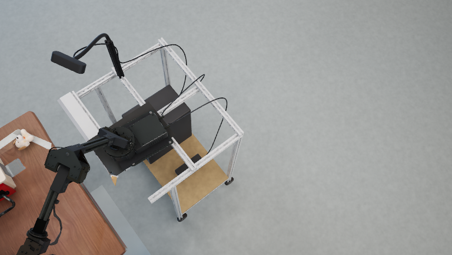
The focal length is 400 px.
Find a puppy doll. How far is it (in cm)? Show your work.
Position in the image: (19, 140)
Edges: (18, 147), (28, 132)
Size in pixels = sqrt((28 - 18)**2 + (147 - 132)**2) = 18 px
True size ~ 5.8 cm
Depth = focal length * true size / size in pixels = 400 * 5.8 / 18 = 128.9 cm
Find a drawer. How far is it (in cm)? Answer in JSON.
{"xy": [9, 190], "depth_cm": 124.7}
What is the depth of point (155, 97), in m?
1.715
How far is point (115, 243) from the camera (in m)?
1.237
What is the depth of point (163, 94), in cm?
172.1
